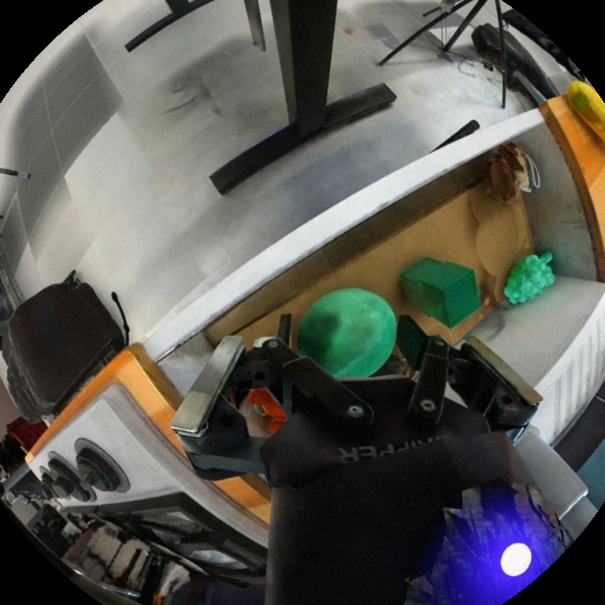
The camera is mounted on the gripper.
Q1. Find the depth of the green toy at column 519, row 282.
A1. Somewhere near 17.8 cm.

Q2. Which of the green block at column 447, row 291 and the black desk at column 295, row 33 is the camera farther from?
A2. I think the black desk.

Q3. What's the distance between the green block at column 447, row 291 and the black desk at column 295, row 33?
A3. Approximately 40.1 cm.

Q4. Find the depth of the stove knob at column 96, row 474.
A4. Its depth is about 9.1 cm.

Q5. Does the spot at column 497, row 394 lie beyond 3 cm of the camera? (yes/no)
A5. Yes

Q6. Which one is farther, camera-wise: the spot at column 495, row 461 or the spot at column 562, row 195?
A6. Probably the spot at column 562, row 195.

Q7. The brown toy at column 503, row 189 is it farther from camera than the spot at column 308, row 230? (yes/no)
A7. Yes

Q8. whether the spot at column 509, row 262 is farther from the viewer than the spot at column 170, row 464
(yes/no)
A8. Yes

